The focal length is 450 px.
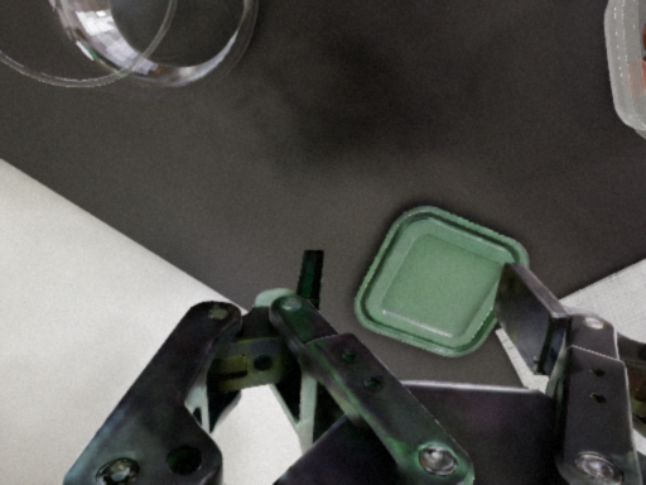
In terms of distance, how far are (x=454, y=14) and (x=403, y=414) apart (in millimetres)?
213

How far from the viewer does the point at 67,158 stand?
25.5 centimetres

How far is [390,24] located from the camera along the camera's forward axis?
0.746ft

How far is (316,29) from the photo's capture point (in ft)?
0.749

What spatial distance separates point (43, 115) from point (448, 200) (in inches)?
9.18

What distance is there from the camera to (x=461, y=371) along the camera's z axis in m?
0.312

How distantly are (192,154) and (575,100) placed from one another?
8.40 inches

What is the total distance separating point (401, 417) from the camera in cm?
7.8

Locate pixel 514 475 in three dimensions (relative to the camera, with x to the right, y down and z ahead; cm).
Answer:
(3.2, 3.9, 7.5)

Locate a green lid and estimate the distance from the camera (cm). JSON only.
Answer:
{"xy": [447, 288], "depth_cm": 28.1}

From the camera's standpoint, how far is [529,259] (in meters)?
0.278

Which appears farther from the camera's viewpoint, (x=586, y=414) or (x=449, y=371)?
(x=449, y=371)

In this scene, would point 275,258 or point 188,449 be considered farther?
point 275,258

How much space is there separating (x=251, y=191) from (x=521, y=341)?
0.170 m

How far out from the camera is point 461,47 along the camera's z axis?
0.231 metres

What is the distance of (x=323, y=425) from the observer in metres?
0.100

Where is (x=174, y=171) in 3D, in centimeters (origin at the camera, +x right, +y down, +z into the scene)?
(-8.6, -4.1, 25.7)
